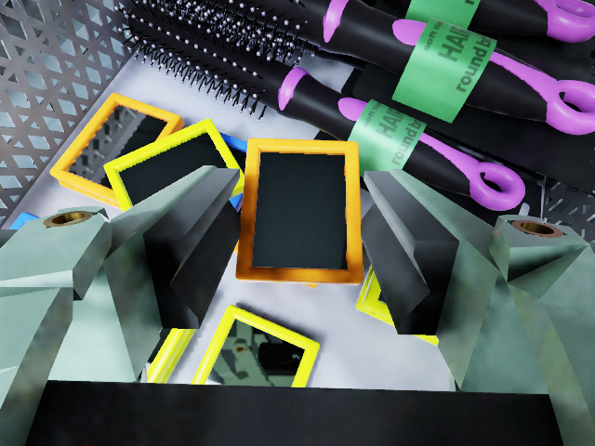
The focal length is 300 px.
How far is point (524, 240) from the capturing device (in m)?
0.040

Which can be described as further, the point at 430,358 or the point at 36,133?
the point at 36,133

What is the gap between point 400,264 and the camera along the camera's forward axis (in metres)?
0.070

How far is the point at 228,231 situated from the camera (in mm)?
91

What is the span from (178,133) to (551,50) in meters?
0.183

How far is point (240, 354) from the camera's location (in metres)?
0.122

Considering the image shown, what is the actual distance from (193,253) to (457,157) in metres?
0.120

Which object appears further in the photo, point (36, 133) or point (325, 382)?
point (36, 133)

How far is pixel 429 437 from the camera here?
0.022 metres

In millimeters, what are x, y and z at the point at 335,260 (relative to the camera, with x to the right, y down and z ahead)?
(12, 12, 100)

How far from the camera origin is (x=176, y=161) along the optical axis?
0.454 feet

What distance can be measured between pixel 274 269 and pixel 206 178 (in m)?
0.035

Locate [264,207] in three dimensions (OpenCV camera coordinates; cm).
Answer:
(-1.2, -0.5, 10.6)

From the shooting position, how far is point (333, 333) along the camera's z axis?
0.129 meters

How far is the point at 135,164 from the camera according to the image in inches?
5.42

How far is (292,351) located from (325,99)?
0.373 feet
